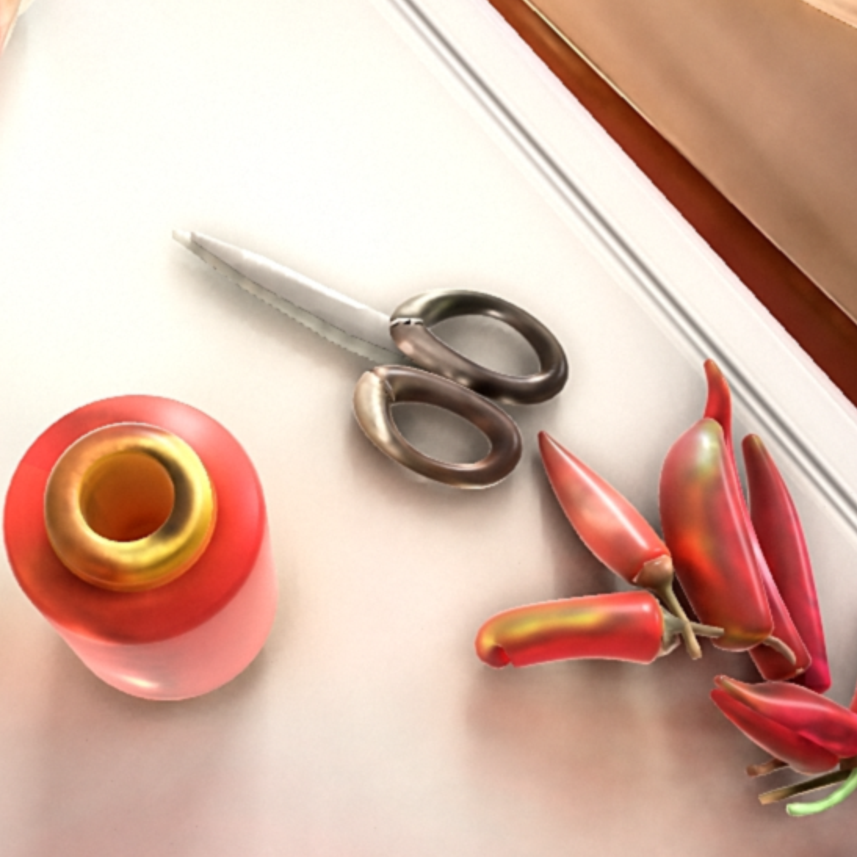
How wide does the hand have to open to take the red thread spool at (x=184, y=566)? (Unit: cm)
5.5 centimetres
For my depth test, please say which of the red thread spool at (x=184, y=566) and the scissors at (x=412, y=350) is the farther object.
the scissors
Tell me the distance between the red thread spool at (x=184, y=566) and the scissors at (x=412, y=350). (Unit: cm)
13.9 centimetres
